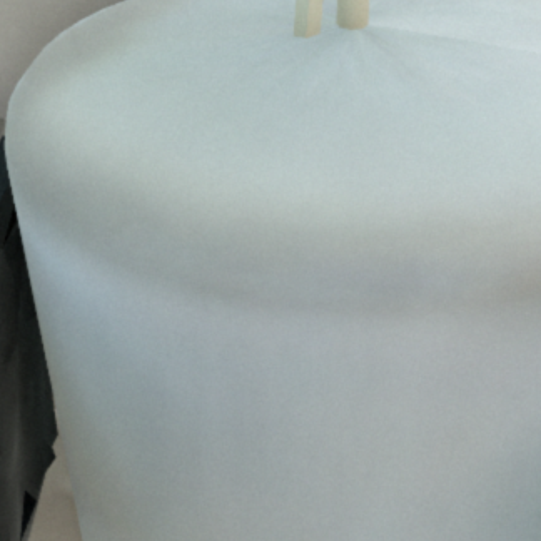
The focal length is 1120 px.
**Depth to the white candle located at (354, 338), please.**
1.9 in

**The surface at (536, 356) — depth?**
2.0 in

**Estimate how far from the lens the surface at (206, 314) is.**
2.0 in

**Seen from the camera, which is farther off, the surface at (37, 338) or the surface at (199, 232)?**
the surface at (37, 338)

**Depth of the surface at (89, 463) from the viewer?**
2.5 in

**Could you estimate how far the surface at (381, 346) is from the camera?**
1.9 in

**Find the depth of the surface at (296, 364).**
2.0 in

